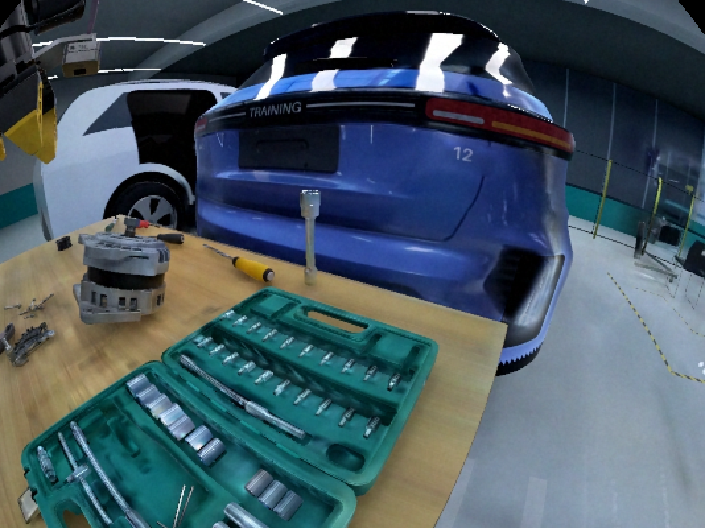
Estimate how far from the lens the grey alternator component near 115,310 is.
The camera is 28.8 cm from the grey alternator component near 115,310.
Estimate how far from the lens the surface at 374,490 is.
The camera is 18.1 cm from the surface at 374,490.
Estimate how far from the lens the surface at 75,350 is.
The camera is 27.2 cm from the surface at 75,350.
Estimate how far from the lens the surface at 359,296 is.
The camera is 45.6 cm from the surface at 359,296.
